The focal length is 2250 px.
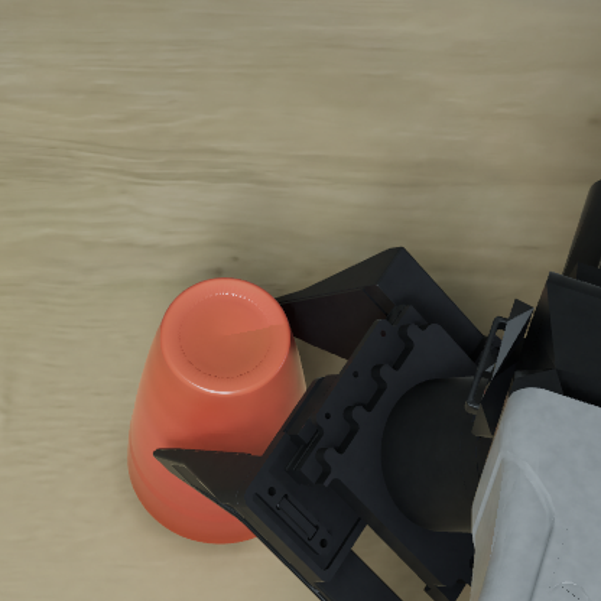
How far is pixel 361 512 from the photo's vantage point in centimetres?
82.2

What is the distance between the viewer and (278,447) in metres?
0.816

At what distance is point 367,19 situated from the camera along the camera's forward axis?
1.084 m

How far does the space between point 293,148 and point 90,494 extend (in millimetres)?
195

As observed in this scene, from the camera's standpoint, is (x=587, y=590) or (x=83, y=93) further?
(x=83, y=93)

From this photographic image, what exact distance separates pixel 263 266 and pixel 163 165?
0.227ft

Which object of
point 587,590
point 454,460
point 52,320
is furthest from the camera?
point 52,320

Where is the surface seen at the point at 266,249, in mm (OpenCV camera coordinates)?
(-16, -23, 1030)

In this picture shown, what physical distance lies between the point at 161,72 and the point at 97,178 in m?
0.064

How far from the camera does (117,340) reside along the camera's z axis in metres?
1.007

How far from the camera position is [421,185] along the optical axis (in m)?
1.048

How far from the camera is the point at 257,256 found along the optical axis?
1028 millimetres

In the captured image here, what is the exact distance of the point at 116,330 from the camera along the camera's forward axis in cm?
100.9

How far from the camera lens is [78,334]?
39.66 inches

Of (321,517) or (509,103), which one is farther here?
(509,103)

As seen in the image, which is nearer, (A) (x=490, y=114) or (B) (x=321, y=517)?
(B) (x=321, y=517)

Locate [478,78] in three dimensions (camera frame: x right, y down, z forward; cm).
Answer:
(8.4, -10.5, 107.3)

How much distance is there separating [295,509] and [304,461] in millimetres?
21

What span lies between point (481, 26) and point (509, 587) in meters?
0.518

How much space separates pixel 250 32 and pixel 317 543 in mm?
337

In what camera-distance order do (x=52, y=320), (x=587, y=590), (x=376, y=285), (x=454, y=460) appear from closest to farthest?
(x=587, y=590) → (x=454, y=460) → (x=376, y=285) → (x=52, y=320)

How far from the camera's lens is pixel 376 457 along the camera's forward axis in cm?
82.0

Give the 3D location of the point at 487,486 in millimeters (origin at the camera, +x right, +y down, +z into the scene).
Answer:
(55, 55, 665)
